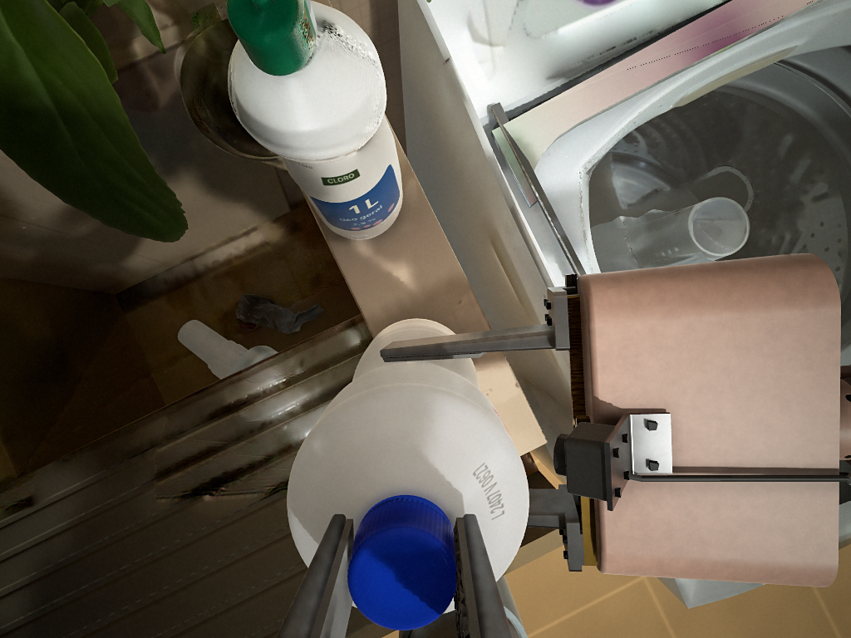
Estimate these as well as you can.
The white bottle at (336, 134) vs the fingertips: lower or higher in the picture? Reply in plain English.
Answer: In the picture, the white bottle at (336, 134) appears higher than the fingertips.
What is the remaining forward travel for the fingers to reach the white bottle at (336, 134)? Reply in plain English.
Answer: The white bottle at (336, 134): 3.5 inches.
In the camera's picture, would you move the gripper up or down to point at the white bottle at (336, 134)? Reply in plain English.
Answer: Should be up.
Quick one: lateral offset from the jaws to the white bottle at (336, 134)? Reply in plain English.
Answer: 1.4 inches to the left.
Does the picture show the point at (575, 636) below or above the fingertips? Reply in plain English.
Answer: The point at (575, 636) appears below the fingertips in the picture.
